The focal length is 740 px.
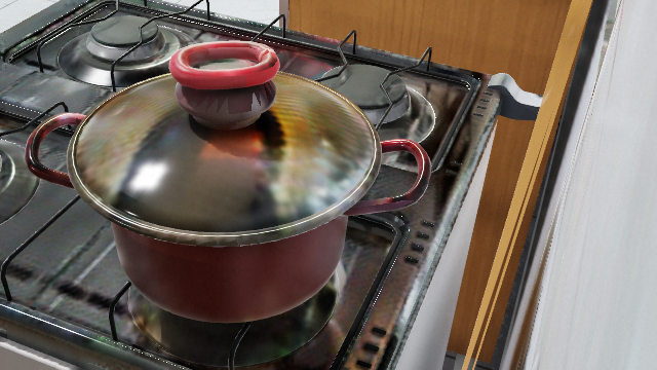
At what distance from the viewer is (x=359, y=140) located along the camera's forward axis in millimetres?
417

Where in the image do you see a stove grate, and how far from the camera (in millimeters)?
(8, 258), 461 millimeters

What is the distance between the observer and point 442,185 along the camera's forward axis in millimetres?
588

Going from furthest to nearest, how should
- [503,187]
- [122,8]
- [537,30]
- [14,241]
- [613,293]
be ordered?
[503,187], [537,30], [122,8], [14,241], [613,293]

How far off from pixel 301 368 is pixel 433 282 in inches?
6.94

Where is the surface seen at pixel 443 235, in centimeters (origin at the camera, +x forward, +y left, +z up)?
(54.7, -8.6, -3.8)

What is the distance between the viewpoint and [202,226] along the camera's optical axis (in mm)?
353

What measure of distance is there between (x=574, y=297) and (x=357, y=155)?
0.14 meters

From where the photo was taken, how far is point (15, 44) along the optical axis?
2.434ft

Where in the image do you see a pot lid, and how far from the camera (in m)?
(159, 169), 0.373 m

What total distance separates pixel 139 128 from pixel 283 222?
10.1cm

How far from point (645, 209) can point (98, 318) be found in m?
0.37

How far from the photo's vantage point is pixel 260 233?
35.3 centimetres

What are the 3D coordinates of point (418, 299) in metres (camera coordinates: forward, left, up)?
(0.496, -0.060, -0.077)

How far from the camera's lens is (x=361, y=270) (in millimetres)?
523

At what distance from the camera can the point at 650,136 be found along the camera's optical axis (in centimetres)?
23.1

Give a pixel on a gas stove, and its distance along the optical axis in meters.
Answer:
[423, 280], 0.506 meters

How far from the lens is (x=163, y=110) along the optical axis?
0.41 meters

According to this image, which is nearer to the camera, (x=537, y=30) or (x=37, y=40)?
(x=37, y=40)
